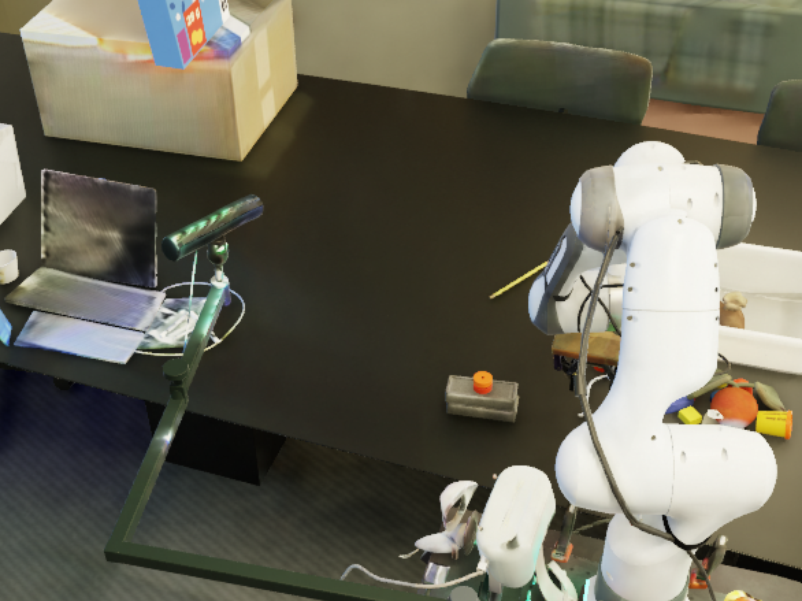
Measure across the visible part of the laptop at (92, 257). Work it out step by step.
Physical size ≈ 29.0 cm
Edges: (80, 317), (108, 180)
Size in the image = sqrt((108 - 80)^2 + (317 - 180)^2) = 140 px
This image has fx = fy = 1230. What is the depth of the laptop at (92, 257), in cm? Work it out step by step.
Depth = focal length * physical size / size in the image = 1230 * 29.0 / 140 = 254.8 cm
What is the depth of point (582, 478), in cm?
146.2
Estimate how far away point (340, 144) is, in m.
2.977
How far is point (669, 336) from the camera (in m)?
1.423
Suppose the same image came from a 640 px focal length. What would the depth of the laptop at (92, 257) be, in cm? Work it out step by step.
Depth = focal length * physical size / size in the image = 640 * 29.0 / 140 = 132.6 cm
